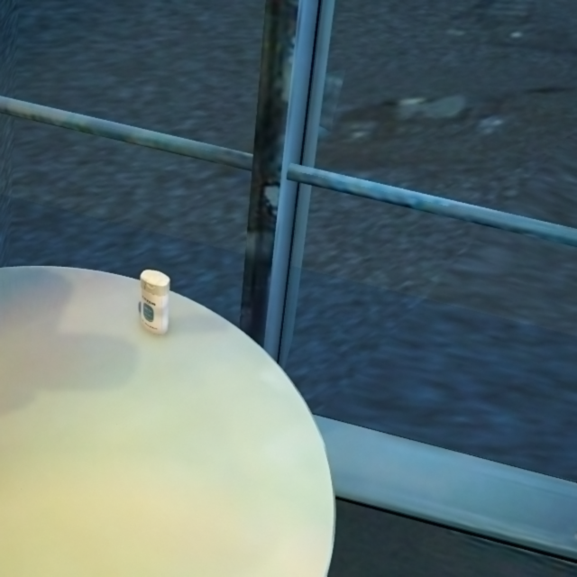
Which one is closer up, the spot at [150, 573] or the spot at [68, 306]? Tell me briefly.
Answer: The spot at [150, 573], it seems.
Judging by depth only, is the spot at [289, 83] nearer to the viewer than the spot at [121, 372]?
Answer: no
How far is it from the spot at [289, 83] over to the white lotion bottle at [154, 308] in feet? A rough figure will do. Tell me briefly.
Answer: Roughly 2 ft.
Tell me the distance from the camera to the white lotion bottle at [154, 308]. (in feet) A rough figure will do. Tell me briefly.
Answer: 7 ft from the camera.
Distance of the spot at [13, 336] from camera < 17 ft?
Answer: yes
Checking: how far is the spot at [35, 317] from my camera right now in feet? A rough figure will do. Tell me briefly.
Answer: 7 ft.
